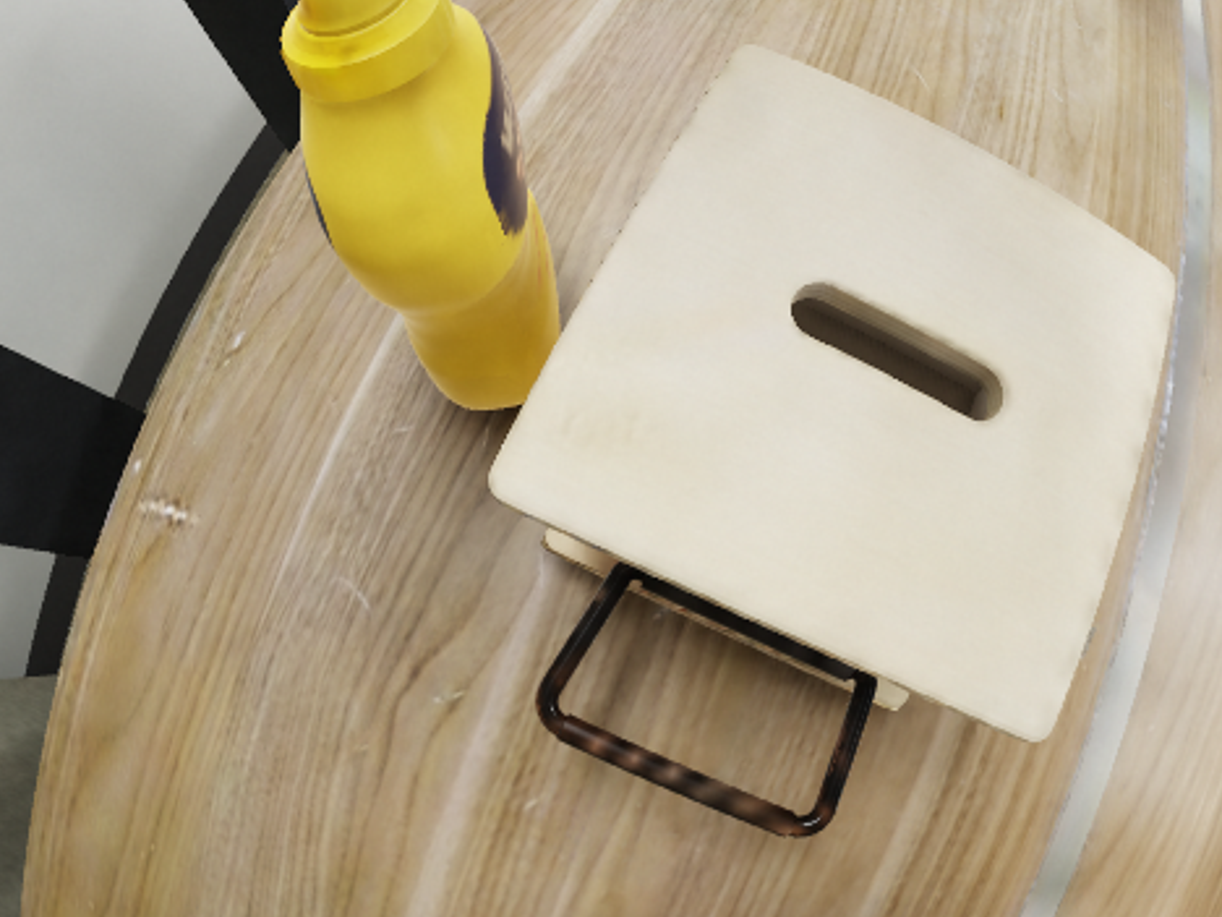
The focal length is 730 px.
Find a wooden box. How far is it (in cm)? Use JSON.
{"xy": [1003, 536], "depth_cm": 16.6}
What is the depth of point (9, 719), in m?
0.822
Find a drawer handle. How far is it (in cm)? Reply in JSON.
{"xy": [667, 777], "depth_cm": 21.2}
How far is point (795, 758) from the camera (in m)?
0.283
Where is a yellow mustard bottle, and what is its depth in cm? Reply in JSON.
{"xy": [387, 173], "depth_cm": 14.2}
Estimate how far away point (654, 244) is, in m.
0.166
